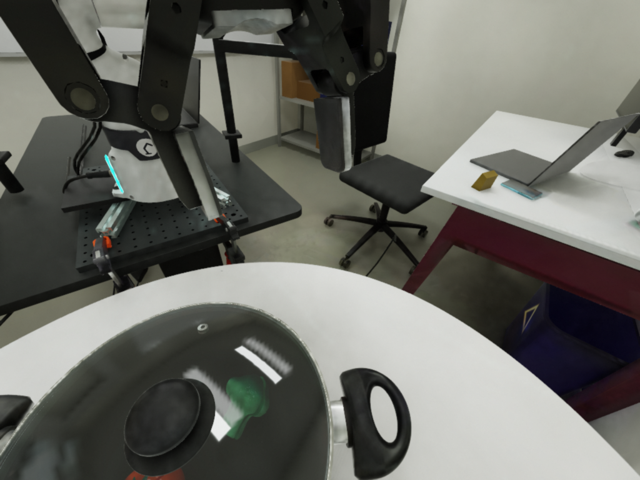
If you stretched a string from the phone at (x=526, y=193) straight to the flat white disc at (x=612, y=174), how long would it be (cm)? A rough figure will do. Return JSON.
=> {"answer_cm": 53}
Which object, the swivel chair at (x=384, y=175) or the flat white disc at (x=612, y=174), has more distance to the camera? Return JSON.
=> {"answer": "swivel chair"}
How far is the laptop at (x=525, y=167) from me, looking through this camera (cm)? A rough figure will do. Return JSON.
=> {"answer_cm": 96}
